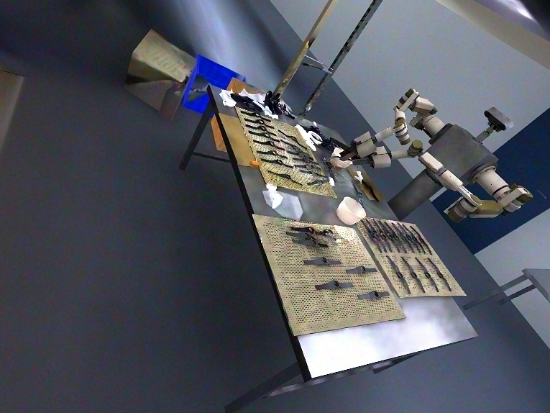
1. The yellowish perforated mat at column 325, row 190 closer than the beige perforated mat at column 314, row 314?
No
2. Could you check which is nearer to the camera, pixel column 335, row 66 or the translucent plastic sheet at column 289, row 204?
The translucent plastic sheet at column 289, row 204.
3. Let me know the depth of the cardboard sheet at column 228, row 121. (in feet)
I'd estimate 5.5 ft.
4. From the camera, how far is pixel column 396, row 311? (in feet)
About 4.4 ft from the camera.
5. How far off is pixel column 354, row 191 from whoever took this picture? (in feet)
6.4 ft, roughly.
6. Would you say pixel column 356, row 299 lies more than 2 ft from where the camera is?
Yes
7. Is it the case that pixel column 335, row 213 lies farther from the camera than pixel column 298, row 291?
Yes
